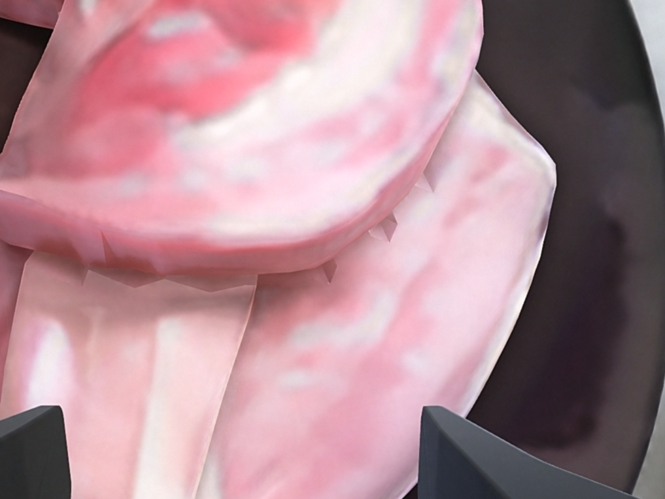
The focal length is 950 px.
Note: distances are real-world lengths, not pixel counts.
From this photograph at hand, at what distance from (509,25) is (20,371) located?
0.403 ft

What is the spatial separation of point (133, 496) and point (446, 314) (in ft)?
0.231

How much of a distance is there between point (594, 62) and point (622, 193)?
0.096ft

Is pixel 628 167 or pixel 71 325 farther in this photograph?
pixel 628 167

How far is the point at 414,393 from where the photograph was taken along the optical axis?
19.5 cm

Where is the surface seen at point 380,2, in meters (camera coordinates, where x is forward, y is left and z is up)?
(0.170, -0.009, 0.044)

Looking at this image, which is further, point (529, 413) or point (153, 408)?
point (529, 413)

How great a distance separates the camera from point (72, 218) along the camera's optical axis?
16.6 cm

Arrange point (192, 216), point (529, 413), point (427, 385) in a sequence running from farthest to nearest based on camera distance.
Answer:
1. point (529, 413)
2. point (427, 385)
3. point (192, 216)

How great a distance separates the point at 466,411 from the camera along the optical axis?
0.667ft

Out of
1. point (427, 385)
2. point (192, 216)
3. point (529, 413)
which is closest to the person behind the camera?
point (192, 216)

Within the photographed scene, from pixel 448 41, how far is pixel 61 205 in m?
0.074

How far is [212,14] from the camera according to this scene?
168 mm

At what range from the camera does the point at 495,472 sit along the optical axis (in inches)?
3.35

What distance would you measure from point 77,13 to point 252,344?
2.79 inches

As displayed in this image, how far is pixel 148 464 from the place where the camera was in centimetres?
17.0

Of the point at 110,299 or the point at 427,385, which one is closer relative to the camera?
the point at 110,299

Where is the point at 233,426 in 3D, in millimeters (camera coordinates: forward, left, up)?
(185, 19, -34)

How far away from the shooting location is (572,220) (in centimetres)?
21.1

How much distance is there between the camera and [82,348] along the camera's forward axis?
0.571ft

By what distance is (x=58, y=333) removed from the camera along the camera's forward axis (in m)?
0.175

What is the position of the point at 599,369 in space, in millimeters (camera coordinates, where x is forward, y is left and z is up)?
(216, -60, -27)

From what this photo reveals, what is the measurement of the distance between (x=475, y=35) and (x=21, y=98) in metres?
0.097
